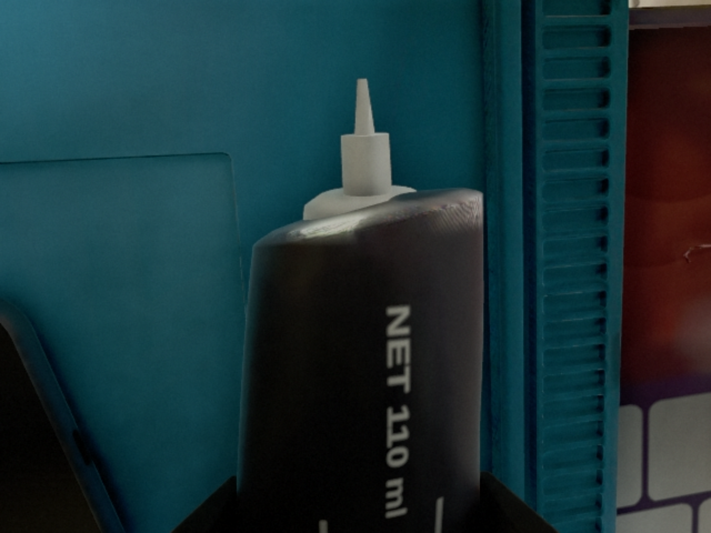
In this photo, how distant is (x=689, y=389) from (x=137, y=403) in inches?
5.58

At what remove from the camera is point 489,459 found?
129mm

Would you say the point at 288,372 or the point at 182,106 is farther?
the point at 182,106

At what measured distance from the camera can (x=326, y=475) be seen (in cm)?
7.4

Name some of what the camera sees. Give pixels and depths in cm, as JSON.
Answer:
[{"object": "black glue tube", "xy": [403, 281], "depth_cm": 6.8}]

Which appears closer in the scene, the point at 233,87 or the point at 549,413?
the point at 233,87

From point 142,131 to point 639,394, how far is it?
5.45 inches

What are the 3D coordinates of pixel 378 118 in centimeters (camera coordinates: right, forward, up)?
(0.5, 11.2, 3.2)

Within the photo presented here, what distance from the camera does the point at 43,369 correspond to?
10.5 cm

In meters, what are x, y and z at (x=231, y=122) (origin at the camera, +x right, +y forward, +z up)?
(-0.026, 0.108, 0.030)

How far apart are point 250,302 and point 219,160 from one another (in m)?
0.043

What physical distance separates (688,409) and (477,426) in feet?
0.297

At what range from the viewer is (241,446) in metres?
0.083

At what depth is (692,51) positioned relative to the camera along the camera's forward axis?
125mm

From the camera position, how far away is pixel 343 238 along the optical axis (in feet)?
0.221

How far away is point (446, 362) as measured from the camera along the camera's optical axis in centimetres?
7.4

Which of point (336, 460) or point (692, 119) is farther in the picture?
point (692, 119)

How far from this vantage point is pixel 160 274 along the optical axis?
0.364 ft
